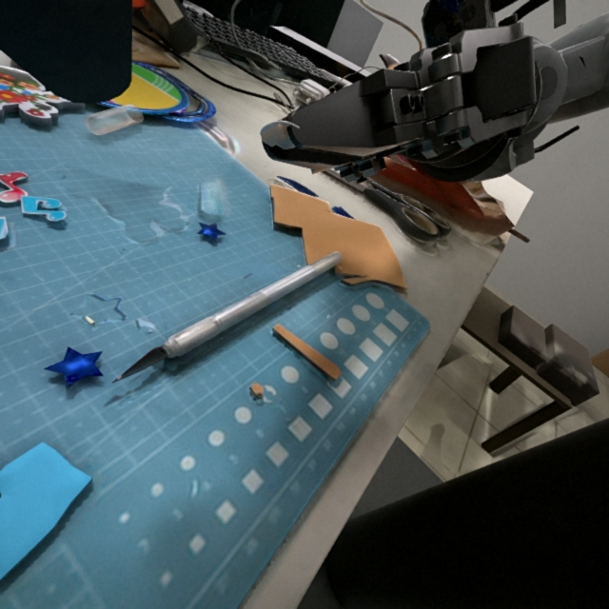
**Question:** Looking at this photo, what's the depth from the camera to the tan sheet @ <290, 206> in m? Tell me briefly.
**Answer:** It's about 0.217 m away.

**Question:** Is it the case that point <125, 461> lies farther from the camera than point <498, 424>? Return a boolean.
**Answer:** False

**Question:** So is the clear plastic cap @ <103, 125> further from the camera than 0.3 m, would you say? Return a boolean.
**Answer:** False

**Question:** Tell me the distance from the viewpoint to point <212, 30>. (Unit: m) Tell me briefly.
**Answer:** About 0.425 m from the camera.

